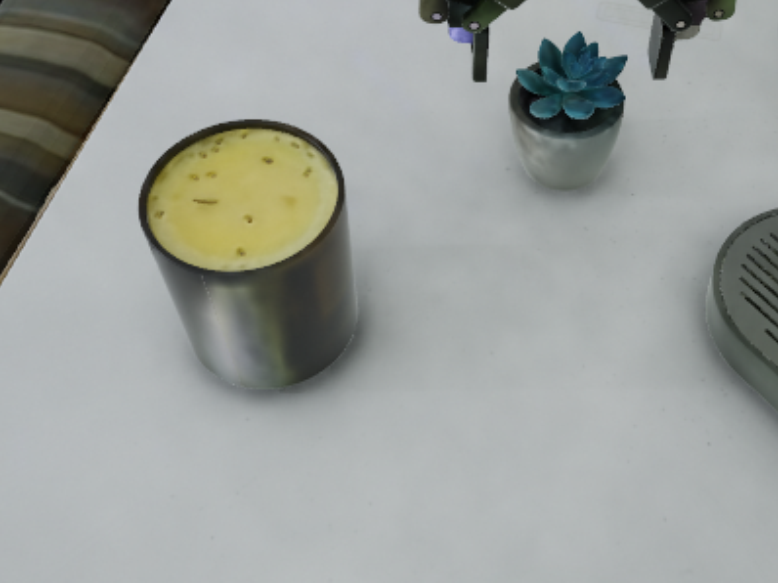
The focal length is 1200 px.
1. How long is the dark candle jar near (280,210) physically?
Roughly 0.127 m at its longest.
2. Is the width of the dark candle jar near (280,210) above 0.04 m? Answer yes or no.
yes
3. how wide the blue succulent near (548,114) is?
0.060 m or so.
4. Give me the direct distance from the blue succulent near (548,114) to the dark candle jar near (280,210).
roughly 0.153 m
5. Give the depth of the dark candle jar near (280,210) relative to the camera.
0.531 m, roughly.
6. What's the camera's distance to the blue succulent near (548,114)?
0.614 m from the camera.
